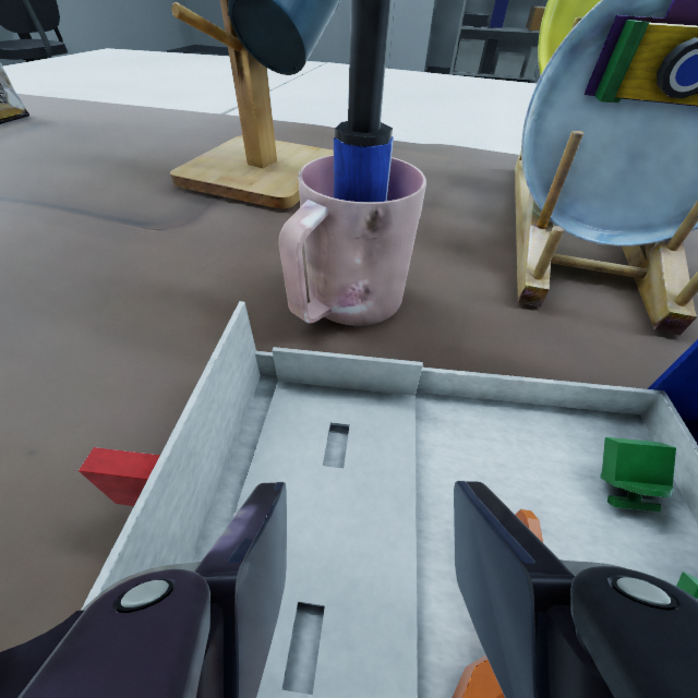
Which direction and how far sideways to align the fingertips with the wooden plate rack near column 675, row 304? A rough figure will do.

Something like 24 cm right.

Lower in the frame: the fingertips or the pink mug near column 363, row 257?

The fingertips are lower in the frame.

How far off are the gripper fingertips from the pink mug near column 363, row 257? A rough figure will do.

Approximately 18 cm.

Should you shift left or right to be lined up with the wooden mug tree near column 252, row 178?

It's left for the wooden mug tree near column 252, row 178.

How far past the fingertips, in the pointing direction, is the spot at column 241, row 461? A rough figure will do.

I'd say 11 cm.

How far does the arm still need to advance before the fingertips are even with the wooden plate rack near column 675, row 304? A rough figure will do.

Estimated 19 cm.

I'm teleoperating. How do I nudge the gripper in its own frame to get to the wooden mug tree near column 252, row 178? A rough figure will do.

You'd move 12 cm left, 25 cm up and 34 cm forward.

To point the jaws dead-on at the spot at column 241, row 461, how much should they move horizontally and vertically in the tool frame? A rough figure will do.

To center the spot at column 241, row 461 on the tool axis, the gripper moves 6 cm left and 2 cm down.

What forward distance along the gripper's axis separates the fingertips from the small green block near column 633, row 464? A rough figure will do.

9 cm from the fingertips.

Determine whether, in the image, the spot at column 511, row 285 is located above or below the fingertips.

The spot at column 511, row 285 appears above the fingertips in the image.

